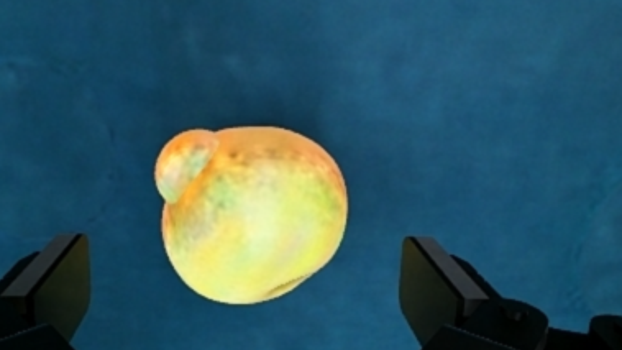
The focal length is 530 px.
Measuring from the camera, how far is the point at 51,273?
11.1 centimetres

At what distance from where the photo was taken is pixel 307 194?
0.618 feet

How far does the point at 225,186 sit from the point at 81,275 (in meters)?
0.061

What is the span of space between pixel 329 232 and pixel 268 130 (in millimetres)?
45

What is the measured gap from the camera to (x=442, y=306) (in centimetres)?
12.1

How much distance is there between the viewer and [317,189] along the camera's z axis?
0.628 feet

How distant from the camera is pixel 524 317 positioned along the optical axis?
104 millimetres

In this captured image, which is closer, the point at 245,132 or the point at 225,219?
the point at 225,219

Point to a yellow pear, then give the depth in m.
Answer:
(220,183), 0.182 m

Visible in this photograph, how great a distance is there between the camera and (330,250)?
0.203 metres

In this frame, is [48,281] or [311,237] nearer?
[48,281]

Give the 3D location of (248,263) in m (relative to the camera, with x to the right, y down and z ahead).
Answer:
(-0.022, 0.031, 0.185)

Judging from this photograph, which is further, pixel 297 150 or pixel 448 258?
pixel 297 150

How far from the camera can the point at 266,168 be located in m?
0.187

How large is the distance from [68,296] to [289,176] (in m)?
0.087

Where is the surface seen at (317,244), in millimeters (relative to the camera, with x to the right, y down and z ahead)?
(2, 25, 193)

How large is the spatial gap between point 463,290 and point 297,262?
0.083 m

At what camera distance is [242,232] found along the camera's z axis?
181 mm
